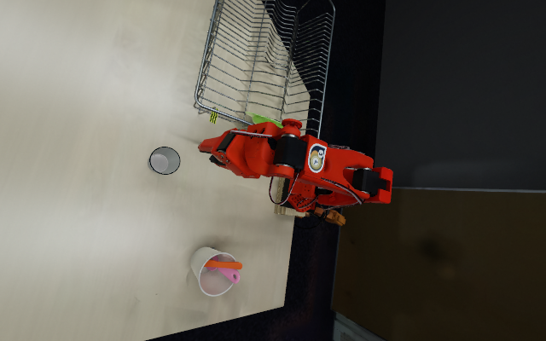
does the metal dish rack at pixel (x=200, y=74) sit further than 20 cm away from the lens yes
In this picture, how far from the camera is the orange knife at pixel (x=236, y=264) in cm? 39.8 cm
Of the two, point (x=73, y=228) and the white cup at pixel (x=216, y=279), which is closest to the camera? point (x=73, y=228)
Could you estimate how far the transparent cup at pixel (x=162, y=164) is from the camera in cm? 41.2 cm
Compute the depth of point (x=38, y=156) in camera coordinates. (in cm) 31.7 cm
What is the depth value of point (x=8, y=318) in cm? 29.5 cm
